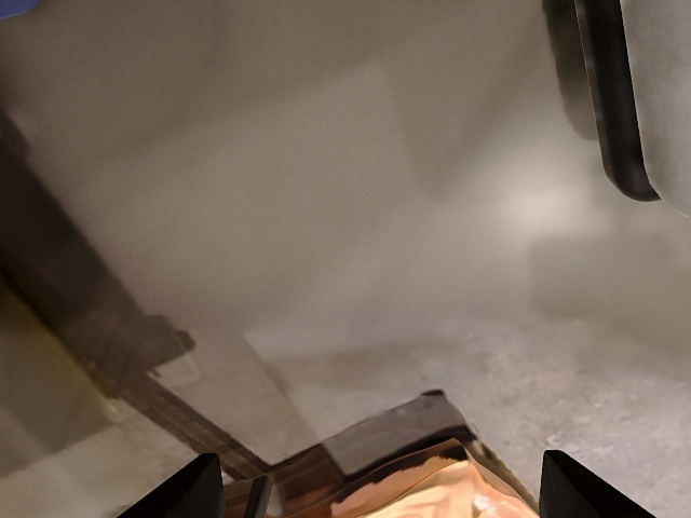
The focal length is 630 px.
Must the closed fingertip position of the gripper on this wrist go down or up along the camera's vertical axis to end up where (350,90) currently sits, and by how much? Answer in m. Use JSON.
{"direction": "up", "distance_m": 0.182}

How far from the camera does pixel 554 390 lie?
0.644 metres

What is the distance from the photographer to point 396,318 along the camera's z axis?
2.043 ft

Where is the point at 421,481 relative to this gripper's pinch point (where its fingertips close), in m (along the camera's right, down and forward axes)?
(0.066, 0.172, 0.485)

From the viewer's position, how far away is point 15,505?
77.7 cm

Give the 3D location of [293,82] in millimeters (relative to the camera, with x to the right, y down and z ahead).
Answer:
(-44, -149, 533)

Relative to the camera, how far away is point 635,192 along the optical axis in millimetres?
447

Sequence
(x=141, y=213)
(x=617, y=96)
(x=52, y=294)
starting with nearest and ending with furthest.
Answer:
(x=617, y=96) < (x=141, y=213) < (x=52, y=294)

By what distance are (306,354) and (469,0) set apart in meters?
0.365

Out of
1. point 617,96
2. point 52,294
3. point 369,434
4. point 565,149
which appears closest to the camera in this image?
point 617,96

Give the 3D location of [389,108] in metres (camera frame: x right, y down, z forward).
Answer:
(0.037, -0.128, 0.536)

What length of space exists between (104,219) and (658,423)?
1.946 feet

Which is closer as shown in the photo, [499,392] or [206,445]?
[499,392]

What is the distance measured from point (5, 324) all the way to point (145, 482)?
244 mm

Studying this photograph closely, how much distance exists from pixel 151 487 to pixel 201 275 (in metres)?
0.297

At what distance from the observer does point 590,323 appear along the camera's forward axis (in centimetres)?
60.8

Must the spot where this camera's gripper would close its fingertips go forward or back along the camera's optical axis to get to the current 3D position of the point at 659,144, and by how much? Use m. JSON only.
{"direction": "forward", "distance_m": 0.253}

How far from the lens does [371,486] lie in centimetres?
64.6

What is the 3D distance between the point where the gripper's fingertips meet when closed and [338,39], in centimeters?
45.8

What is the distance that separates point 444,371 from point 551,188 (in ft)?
0.704

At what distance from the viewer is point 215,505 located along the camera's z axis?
110 millimetres

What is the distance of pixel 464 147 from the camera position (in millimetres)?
545

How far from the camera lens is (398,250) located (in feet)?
1.940

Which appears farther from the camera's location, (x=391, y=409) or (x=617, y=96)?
(x=391, y=409)

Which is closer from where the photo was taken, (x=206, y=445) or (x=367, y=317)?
(x=367, y=317)

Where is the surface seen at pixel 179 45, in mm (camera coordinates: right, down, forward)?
(-139, -178, 527)

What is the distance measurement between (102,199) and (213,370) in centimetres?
21.0
